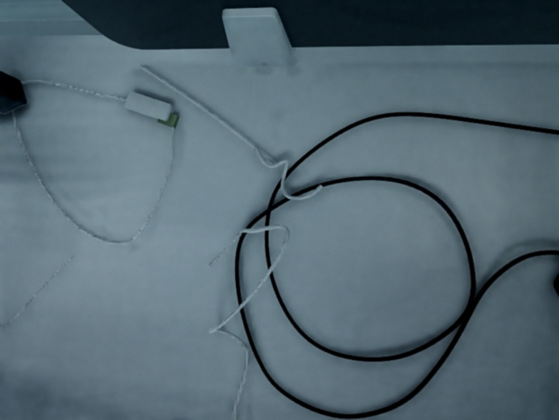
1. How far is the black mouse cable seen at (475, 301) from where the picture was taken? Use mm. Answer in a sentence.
The black mouse cable seen at (475, 301) lies at roughly 192 millimeters from the camera.
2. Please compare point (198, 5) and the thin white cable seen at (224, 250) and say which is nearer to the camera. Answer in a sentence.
Looking at point (198, 5) and the thin white cable seen at (224, 250), the camera sits closer to point (198, 5).
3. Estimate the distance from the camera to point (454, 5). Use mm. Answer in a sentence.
The camera depth at point (454, 5) is 147 millimeters.
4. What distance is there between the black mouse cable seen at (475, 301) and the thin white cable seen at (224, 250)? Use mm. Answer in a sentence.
The distance separating the black mouse cable seen at (475, 301) and the thin white cable seen at (224, 250) is roughly 180 millimeters.
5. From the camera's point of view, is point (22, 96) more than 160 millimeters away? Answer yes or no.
yes
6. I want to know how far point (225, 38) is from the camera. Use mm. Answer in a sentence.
Point (225, 38) has a depth from the camera of 186 millimeters.
